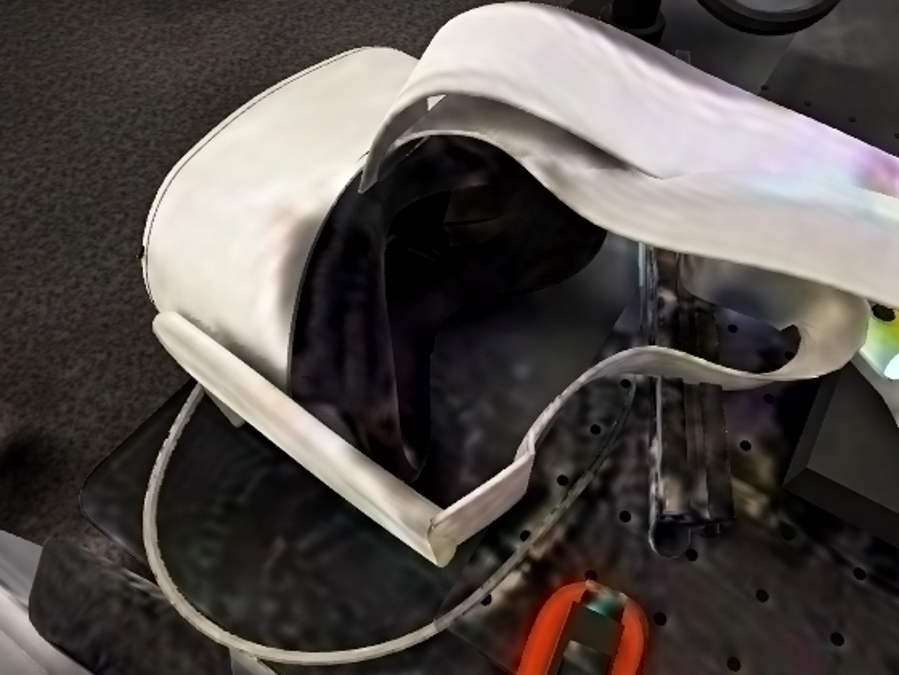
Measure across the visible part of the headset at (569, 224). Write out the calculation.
True size ≈ 18.2 cm
Edges: (213, 395), (800, 114)
Apparent size = √((800 − 213)² + (395 − 114)²) = 651 px
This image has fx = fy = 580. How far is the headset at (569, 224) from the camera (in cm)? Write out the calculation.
Depth = focal length × true size / apparent size = 580 × 18.2 / 651 = 16.2 cm
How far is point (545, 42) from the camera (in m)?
0.149
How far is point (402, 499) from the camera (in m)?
0.145
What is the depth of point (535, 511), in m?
0.209
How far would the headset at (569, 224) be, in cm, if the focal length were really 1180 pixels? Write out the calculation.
Depth = focal length × true size / apparent size = 1180 × 18.2 / 651 = 33.0 cm
